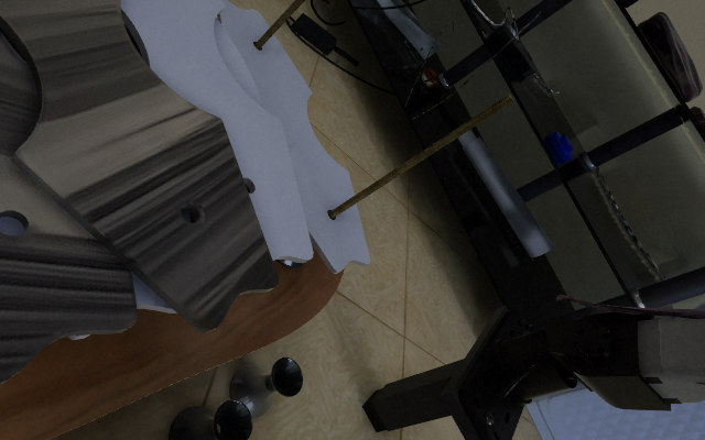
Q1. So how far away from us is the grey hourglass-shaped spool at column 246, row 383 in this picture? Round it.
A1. It's 0.48 m away.

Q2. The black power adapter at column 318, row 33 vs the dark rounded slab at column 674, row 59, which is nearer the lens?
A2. The dark rounded slab sits closer.

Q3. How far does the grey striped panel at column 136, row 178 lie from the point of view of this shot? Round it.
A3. The camera is 0.22 m from the grey striped panel at column 136, row 178.

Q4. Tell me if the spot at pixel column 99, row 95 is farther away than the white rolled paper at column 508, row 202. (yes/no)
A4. No.

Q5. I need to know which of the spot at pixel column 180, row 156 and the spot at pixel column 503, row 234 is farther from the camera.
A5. The spot at pixel column 503, row 234 is farther.

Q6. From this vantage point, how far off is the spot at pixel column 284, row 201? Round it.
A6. Depth: 0.30 m.

